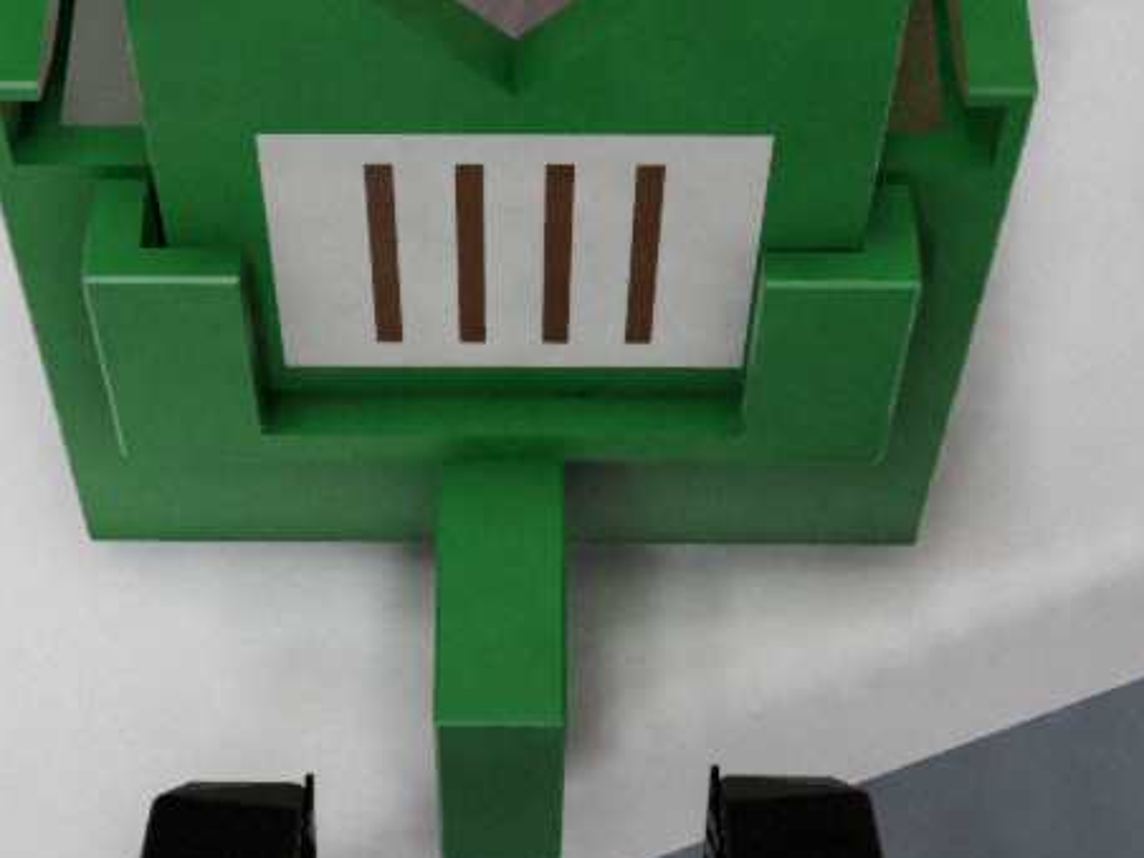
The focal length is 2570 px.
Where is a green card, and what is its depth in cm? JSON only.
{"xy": [423, 211], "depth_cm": 14.4}
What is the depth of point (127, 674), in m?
0.181
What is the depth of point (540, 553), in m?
0.159
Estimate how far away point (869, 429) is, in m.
0.159
